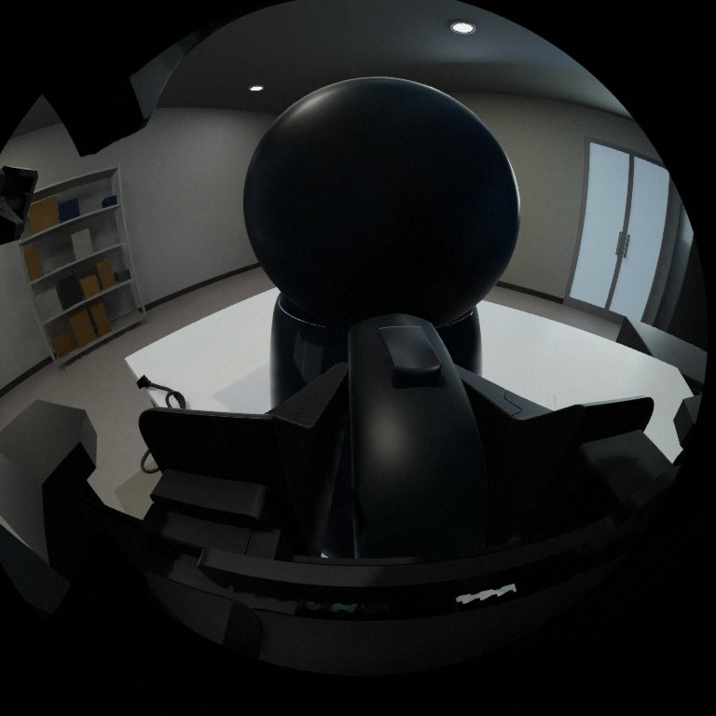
[INFO] the spot at pixel (274, 252) depth value: 9 cm
[INFO] the spot at pixel (453, 170) depth estimate: 8 cm
[INFO] camera range to the spot at pixel (475, 365): 13 cm
[INFO] the spot at pixel (419, 86) depth value: 7 cm
[INFO] spatial distance the spot at pixel (365, 113) to the spot at pixel (169, 558): 13 cm
